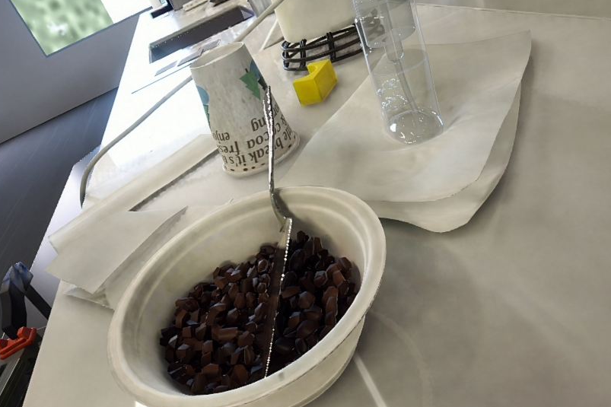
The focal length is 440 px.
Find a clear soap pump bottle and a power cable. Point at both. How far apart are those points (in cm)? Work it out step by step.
Clear soap pump bottle: pixel (415, 116), depth ≈ 36.6 cm
Power cable: pixel (116, 141), depth ≈ 59.2 cm
Difference in the image plane ≈ 32.7 cm
Depth difference = 59.2 − 36.6 = 22.6 cm
Total distance = √(difference in the image plane² + depth difference²) = √(32.7² + 22.6²) = 39.7 cm
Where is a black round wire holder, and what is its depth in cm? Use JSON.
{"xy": [303, 47], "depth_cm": 65.2}
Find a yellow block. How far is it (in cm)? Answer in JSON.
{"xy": [324, 78], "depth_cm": 55.7}
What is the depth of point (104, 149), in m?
0.591
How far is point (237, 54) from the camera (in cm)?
41.5
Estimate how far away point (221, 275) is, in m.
0.292
